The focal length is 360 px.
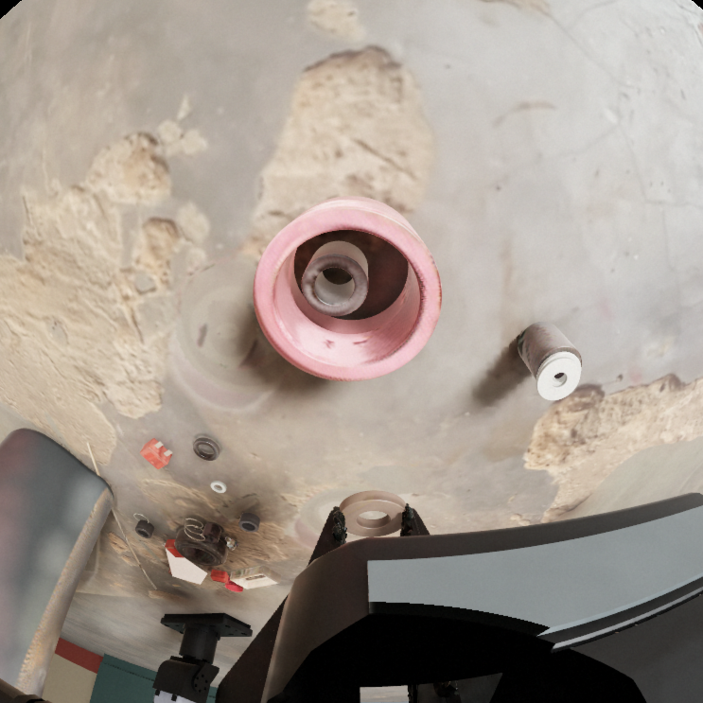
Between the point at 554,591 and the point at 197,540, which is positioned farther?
the point at 197,540

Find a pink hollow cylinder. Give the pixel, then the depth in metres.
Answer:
(282, 312), 0.141 metres

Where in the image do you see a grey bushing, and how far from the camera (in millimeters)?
[319,299], 152 millimeters

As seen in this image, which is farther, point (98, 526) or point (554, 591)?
point (98, 526)

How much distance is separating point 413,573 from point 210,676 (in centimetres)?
65.1

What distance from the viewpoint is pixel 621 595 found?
1.1cm

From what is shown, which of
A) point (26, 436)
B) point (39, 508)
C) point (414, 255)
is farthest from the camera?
point (26, 436)

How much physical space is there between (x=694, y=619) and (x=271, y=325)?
13.8cm

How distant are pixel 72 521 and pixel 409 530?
11.34 inches

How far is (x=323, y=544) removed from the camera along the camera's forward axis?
0.093 m

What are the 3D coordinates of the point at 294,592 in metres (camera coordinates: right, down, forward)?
(-0.004, 0.015, 0.018)

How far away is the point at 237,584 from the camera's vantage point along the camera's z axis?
0.344 m

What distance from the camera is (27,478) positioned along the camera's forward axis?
20.0 centimetres

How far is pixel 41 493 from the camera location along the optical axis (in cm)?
20.2

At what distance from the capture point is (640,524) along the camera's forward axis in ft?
0.055

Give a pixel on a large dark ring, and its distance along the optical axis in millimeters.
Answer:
(201,555), 312 millimeters

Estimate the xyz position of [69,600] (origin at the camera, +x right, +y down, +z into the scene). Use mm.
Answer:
(-232, 189, 173)

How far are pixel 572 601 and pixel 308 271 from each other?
144 mm

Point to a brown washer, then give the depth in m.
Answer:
(351, 508), 0.108 m

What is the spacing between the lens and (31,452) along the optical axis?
218mm

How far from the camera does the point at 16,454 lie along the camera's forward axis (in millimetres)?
208
